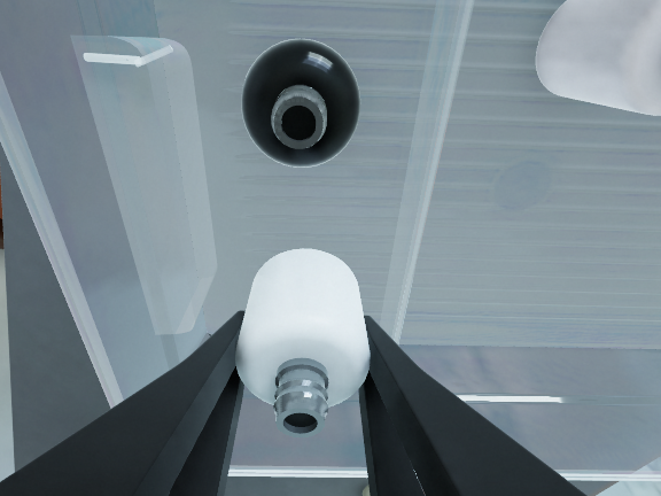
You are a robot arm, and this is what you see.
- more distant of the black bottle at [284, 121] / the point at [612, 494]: the point at [612, 494]
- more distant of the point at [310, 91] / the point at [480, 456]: the point at [310, 91]
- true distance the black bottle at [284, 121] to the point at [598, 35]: 8 centimetres
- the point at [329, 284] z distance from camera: 9 centimetres
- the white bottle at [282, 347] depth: 8 centimetres
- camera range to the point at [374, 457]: 9 centimetres
